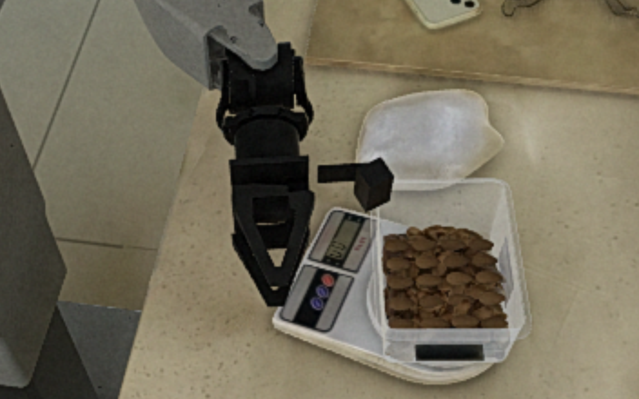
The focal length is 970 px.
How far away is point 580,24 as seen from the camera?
118.7 centimetres

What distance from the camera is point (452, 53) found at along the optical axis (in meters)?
1.160

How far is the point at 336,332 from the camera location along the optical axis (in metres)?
0.929

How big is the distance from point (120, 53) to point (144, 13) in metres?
1.378

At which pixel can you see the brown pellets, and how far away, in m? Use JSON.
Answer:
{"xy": [465, 307], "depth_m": 0.863}

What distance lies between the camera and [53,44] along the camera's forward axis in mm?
2281

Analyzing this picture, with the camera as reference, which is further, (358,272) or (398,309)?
(358,272)

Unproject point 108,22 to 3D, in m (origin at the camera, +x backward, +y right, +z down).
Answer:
(-2.324, -0.510, -0.427)

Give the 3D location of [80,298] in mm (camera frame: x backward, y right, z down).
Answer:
(-1870, -468, 194)

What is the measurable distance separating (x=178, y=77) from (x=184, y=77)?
0.013m

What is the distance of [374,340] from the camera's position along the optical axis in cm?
92.1

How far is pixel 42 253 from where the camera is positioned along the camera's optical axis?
1.062 m

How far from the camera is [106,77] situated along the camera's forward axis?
2.218 meters

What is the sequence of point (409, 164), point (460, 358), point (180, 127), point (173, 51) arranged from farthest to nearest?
point (180, 127) → point (409, 164) → point (173, 51) → point (460, 358)

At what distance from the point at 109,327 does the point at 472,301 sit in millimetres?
852

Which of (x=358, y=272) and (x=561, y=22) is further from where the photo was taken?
(x=561, y=22)

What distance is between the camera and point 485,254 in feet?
2.972

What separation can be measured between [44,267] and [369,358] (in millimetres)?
397
